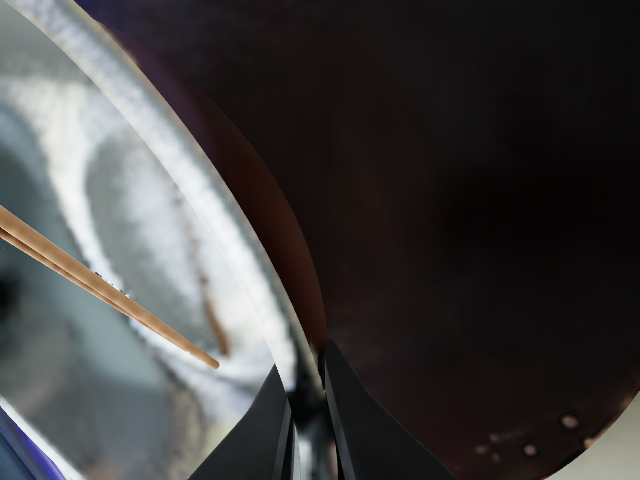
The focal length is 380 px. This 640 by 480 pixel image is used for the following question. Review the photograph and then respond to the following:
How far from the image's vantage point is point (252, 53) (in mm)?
140

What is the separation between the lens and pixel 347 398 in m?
0.077

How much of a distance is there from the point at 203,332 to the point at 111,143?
95mm

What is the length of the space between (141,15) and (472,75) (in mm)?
133

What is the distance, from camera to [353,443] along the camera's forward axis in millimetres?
63

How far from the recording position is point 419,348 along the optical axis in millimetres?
159

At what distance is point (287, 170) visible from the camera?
15.4 centimetres

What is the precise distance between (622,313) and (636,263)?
17mm

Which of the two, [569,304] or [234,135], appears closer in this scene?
[234,135]

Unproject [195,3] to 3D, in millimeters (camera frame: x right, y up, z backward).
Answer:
(-46, 88, -143)

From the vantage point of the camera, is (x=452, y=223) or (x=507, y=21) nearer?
(x=507, y=21)

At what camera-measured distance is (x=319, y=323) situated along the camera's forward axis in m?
0.097

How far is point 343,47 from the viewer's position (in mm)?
125

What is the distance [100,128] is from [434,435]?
0.647 ft

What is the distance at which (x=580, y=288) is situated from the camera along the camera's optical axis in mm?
121

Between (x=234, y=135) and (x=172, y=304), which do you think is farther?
(x=172, y=304)

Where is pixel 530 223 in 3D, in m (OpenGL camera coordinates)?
(0.066, 0.005, -0.120)

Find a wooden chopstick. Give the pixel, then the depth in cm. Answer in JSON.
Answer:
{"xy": [42, 244], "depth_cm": 14.8}
